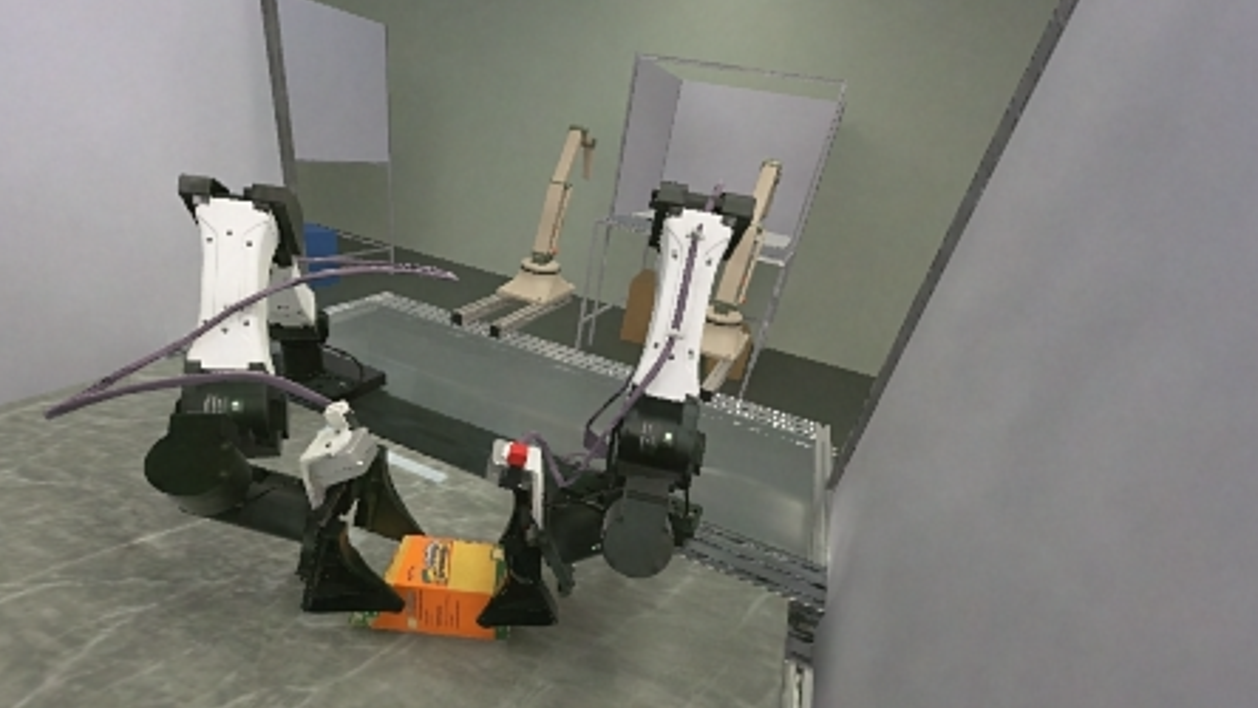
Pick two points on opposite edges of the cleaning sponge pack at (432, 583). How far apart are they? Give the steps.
Physical size ≈ 9.4 cm
Edge pixels: (428, 634), (437, 538)
Size in pixels = sqrt((437 - 428)^2 + (634 - 538)^2) = 96 px
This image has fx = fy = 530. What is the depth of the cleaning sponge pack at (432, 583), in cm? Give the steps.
Distance from the camera = focal length * physical size / size in pixels = 530 * 9.4 / 96 = 51.9 cm
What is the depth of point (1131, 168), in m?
0.333
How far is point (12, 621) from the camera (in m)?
0.484
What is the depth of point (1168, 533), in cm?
20.8
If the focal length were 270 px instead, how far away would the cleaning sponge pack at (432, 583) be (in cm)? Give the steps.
Distance from the camera = focal length * physical size / size in pixels = 270 * 9.4 / 96 = 26.4 cm
